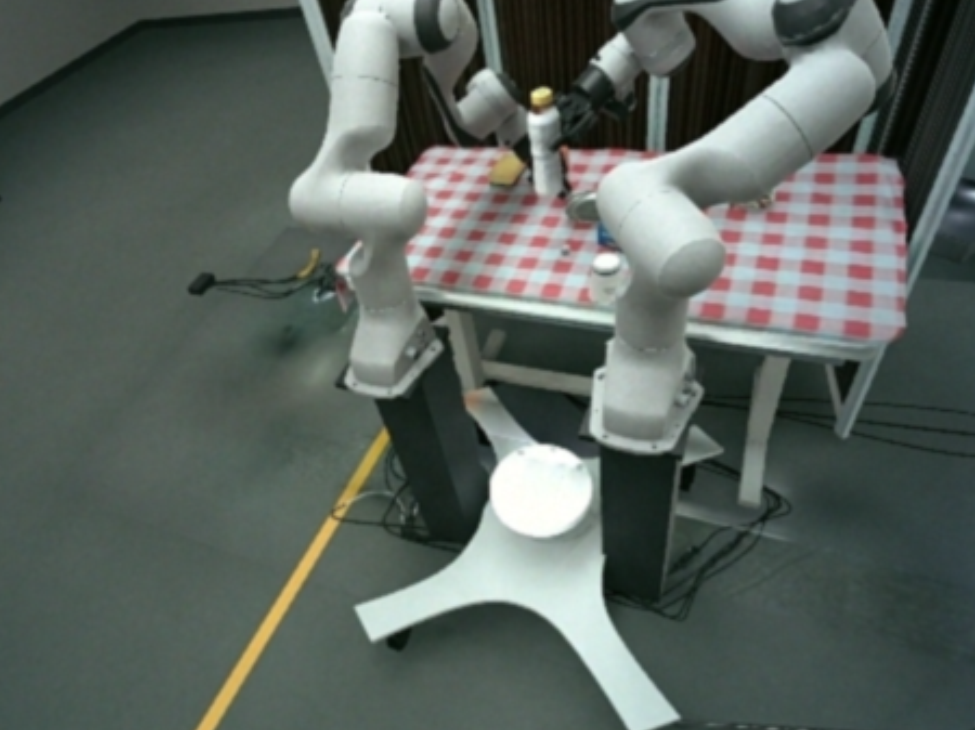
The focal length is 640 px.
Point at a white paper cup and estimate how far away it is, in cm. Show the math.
Position in the image: (603, 295)
Edges: (603, 305), (608, 251)
Size in pixels = √((608 - 603)² + (305 - 251)²) = 54 px
Real size ≈ 10.7 cm
Depth = focal length · real size / size in pixels = 640 · 10.7 / 54 = 126.8 cm
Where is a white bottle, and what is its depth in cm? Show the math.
Position in the image: (549, 124)
Edges: (542, 104), (547, 196)
Size in pixels = √((547 - 542)² + (196 - 104)²) = 92 px
Real size ≈ 19.1 cm
Depth = focal length · real size / size in pixels = 640 · 19.1 / 92 = 132.9 cm
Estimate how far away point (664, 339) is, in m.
0.988
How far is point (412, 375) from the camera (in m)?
1.264
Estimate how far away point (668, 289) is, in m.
0.834
